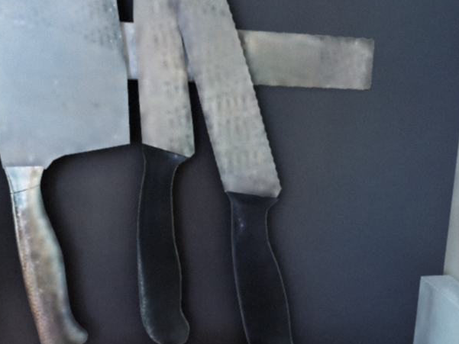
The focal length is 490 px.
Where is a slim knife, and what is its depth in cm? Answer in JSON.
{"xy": [240, 138], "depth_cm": 31.3}
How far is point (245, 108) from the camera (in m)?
0.311
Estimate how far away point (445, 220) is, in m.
0.371
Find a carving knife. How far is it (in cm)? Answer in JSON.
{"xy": [168, 56], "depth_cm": 29.6}
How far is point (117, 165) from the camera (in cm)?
31.6
